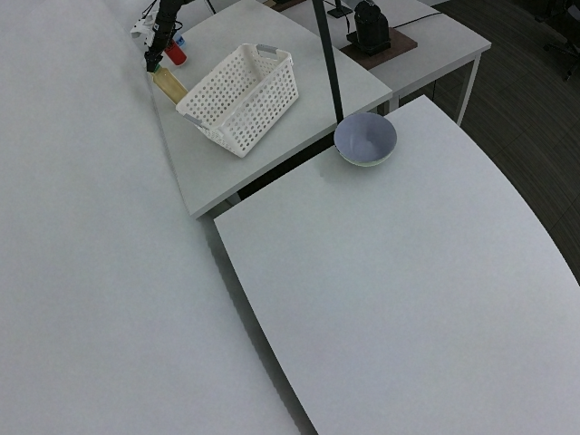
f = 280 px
From the bowl located at column 375, row 137 to the white basket located at column 230, row 124 it is 12.4 inches.
From the soda can located at column 173, row 51 to the yellow drink bottle located at column 163, row 77 it is 10.2 inches.
From the spot at column 301, row 377 to the spot at column 51, row 281 it is 16.9 inches.
From the spot at column 549, row 198 to the spot at column 352, row 108 it is 50.9 inches.
